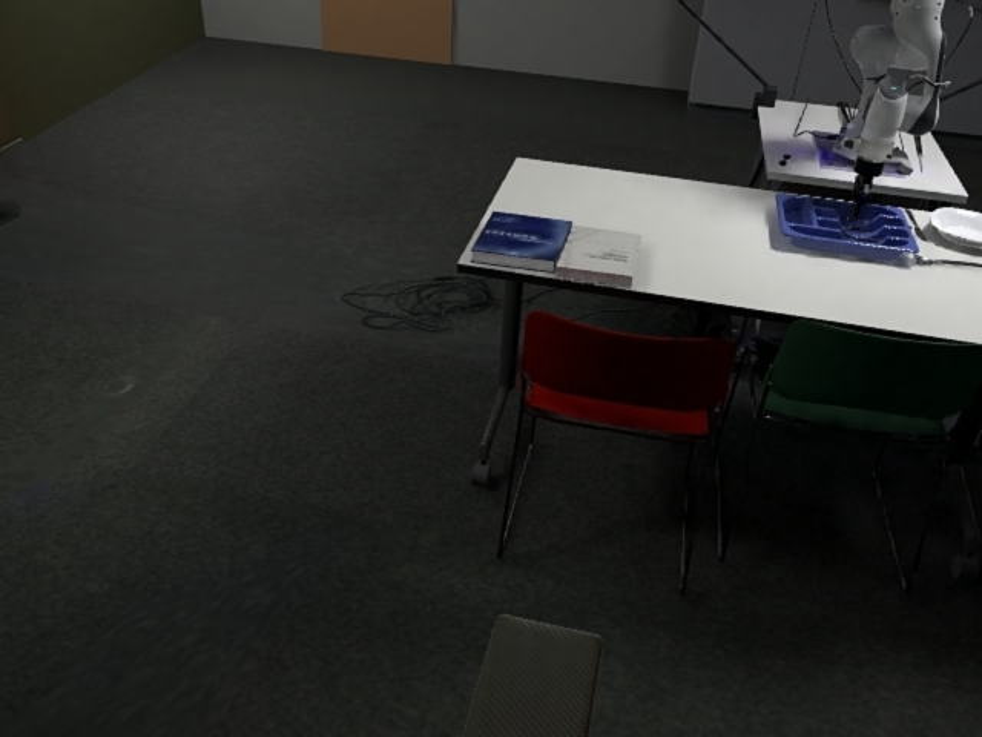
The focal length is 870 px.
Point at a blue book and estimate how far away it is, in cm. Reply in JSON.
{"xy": [499, 231], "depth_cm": 223.0}
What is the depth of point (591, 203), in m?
2.487
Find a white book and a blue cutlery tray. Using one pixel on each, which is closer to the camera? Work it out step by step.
White book: pixel (612, 263), depth ≈ 212.0 cm
Blue cutlery tray: pixel (890, 224), depth ≈ 240.8 cm
Depths: 212.0 < 240.8
Answer: white book
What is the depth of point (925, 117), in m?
2.292
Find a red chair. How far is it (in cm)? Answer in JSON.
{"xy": [688, 370], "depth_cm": 195.4}
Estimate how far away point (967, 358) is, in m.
1.940
